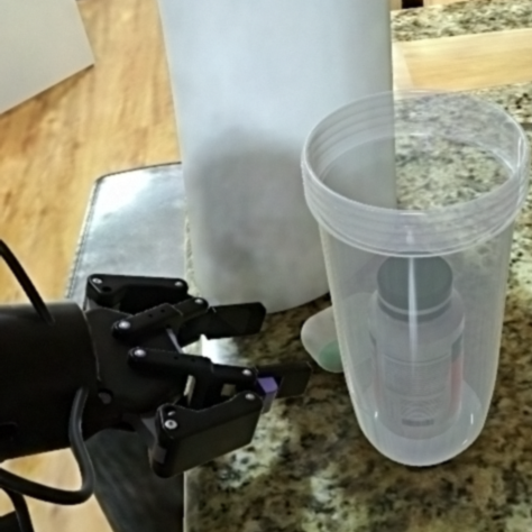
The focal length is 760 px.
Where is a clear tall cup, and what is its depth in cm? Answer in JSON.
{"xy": [420, 352], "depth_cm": 34.3}
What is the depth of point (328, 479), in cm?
41.6
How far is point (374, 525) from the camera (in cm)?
39.3
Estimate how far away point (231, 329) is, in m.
0.471
